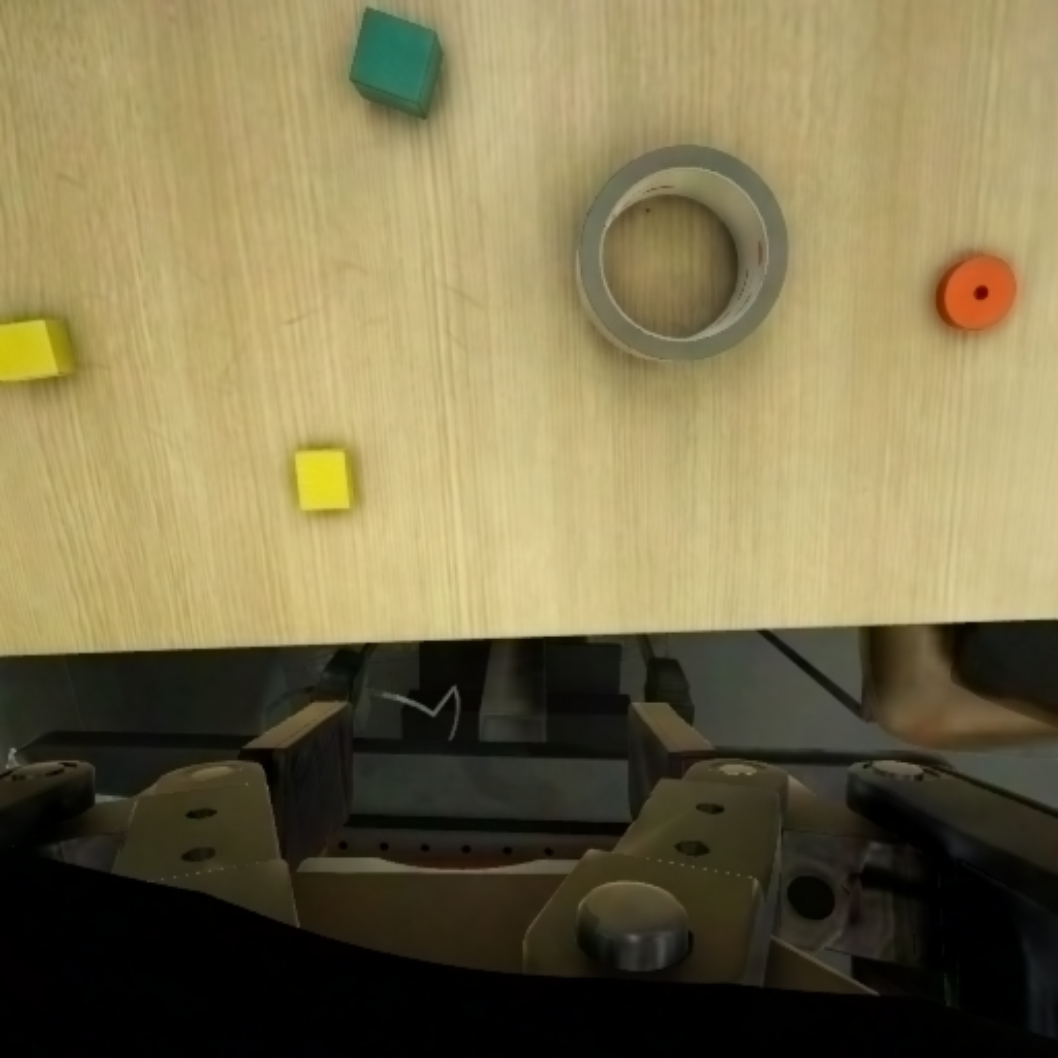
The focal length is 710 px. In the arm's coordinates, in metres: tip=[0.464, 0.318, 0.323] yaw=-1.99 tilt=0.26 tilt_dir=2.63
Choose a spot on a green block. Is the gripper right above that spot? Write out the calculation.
Green block: at (408, 83)
Spot straight below the gripper: (527, 496)
Gap right in the image ≈ -0.055 m
Gap up in the image ≈ 0.201 m
Image right, in the arm's axes = (cos(yaw), sin(yaw)) = (cos(-1.99), sin(-1.99)) = (-0.407, -0.913)
Image up, in the arm's axes = (-sin(yaw), cos(yaw)) = (0.913, -0.407)
Move = gap right × image right + gap up × image up = -0.055 × (-0.407, -0.913) + 0.201 × (0.913, -0.407) = (0.206, -0.032) m
New position = tip + move = (0.464, 0.318) + (0.206, -0.032) = (0.670, 0.286) m
Distance to move = √(0.206² + (-0.032)²) = 0.208 m
Lined up (within 0.02 m)? 0.208 ≥ 0.02, so no
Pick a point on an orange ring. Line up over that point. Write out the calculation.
Orange ring: at (957, 288)
Spot straight below the gripper: (527, 496)
Gap right in the image ≈ 0.220 m
Gap up in the image ≈ 0.110 m
Image right, in the arm's axes = (cos(yaw), sin(yaw)) = (cos(-1.99), sin(-1.99)) = (-0.407, -0.913)
Image up, in the arm's axes = (-sin(yaw), cos(yaw)) = (0.913, -0.407)
Move = gap right × image right + gap up × image up = 0.220 × (-0.407, -0.913) + 0.110 × (0.913, -0.407) = (0.011, -0.246) m
New position = tip + move = (0.464, 0.318) + (0.011, -0.246) = (0.475, 0.072) m
Distance to move = √(0.011² + (-0.246)²) = 0.246 m
Lined up before moving (within 0.02 m)? 0.246 ≥ 0.02, so no
